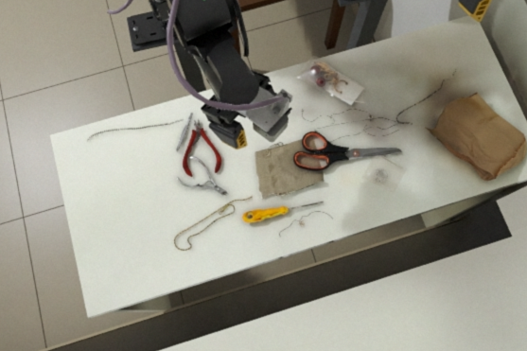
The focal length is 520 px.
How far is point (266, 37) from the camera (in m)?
1.960
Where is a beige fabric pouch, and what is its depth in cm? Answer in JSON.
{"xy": [280, 170], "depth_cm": 104.1}
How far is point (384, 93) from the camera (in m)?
1.090
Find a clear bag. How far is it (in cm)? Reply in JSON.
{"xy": [381, 177], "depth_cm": 102.7}
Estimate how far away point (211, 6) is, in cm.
67.8
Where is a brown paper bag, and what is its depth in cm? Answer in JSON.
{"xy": [478, 144], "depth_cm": 101.8}
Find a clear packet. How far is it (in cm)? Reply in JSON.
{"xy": [350, 89], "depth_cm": 108.1}
